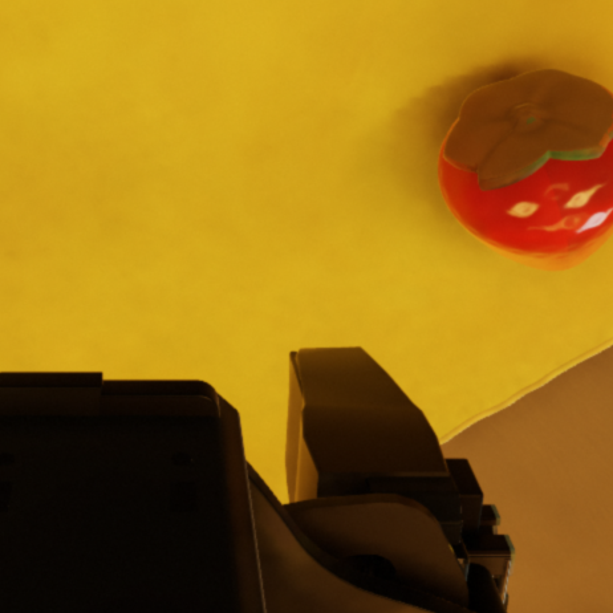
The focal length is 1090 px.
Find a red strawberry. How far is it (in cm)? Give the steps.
Location: (496, 162)
Edges: (497, 252), (585, 76)
Apparent size = √((585 − 497)² + (252 − 76)²) = 197 px
Actual size ≈ 4.1 cm
Depth = focal length × actual size ÷ apparent size = 1090 × 4.1 ÷ 197 = 22.7 cm
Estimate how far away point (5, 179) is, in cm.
27.1
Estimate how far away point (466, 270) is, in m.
0.272
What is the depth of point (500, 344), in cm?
28.0
